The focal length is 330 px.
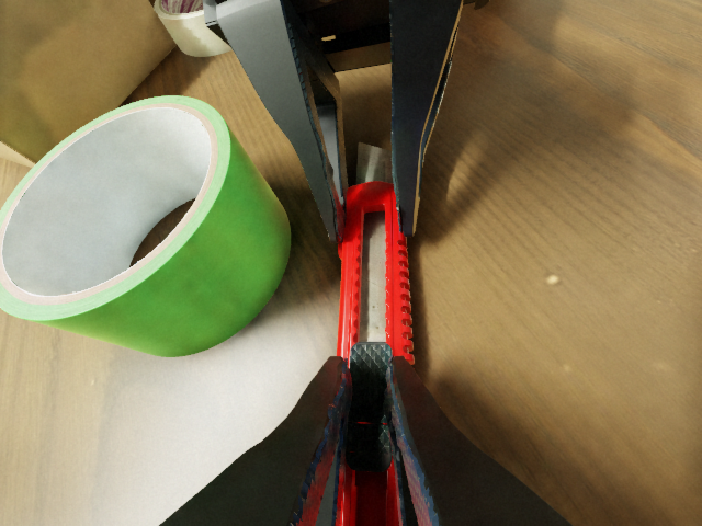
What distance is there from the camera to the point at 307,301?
128 millimetres

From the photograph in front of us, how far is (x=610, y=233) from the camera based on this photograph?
0.11 meters

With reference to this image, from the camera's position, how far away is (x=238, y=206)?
10.4 centimetres

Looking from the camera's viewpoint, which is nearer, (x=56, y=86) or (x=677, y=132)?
(x=677, y=132)

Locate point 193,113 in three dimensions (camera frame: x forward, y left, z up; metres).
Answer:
(0.116, 0.056, 0.053)

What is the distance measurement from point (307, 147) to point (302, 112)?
0.01 m

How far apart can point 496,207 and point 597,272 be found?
0.132 ft

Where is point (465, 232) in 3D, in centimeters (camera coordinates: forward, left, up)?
(12.7, -4.4, 1.2)

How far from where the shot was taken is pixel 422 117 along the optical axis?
0.318ft

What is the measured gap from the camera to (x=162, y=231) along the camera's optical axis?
0.16 metres

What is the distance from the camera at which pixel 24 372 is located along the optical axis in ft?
0.47

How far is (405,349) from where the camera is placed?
10.3 centimetres

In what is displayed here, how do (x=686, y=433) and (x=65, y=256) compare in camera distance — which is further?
(x=65, y=256)

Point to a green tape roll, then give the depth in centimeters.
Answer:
(56,275), 12.0 centimeters

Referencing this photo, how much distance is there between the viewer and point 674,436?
0.283 feet

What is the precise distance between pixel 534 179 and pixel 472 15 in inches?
4.79

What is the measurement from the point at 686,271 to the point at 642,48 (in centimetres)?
11.2

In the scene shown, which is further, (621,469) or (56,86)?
(56,86)
